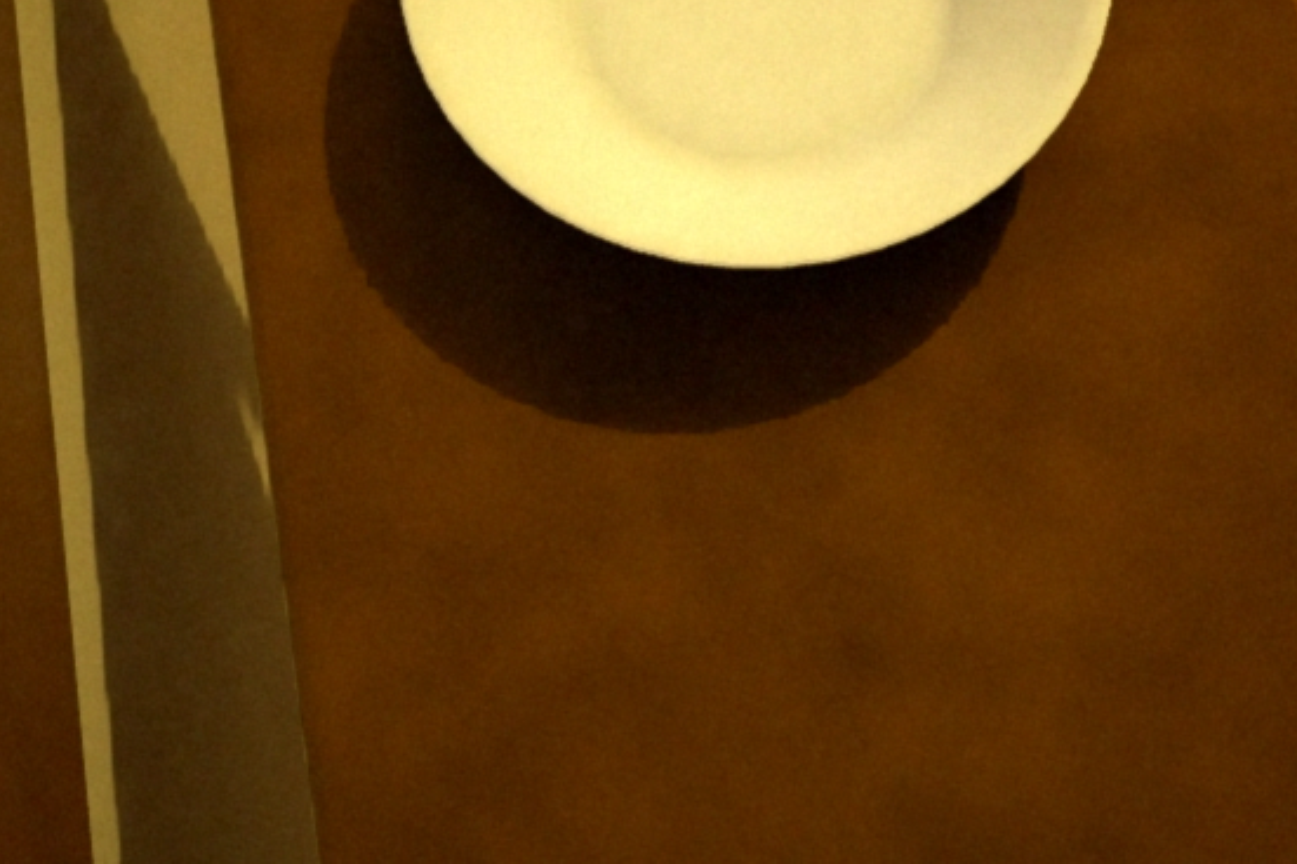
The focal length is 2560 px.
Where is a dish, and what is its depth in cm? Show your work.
Location: (855, 43)
Opposite edges: (403, 1), (1110, 1)
Apparent span = 1110 - 403 = 707 px
Actual span ~ 17.4 cm
Distance from the camera = focal length * actual span / apparent span = 2560 * 17.4 / 707 = 63.0 cm
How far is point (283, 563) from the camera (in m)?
0.605
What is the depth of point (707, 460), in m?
0.615
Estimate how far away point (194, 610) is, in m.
0.827
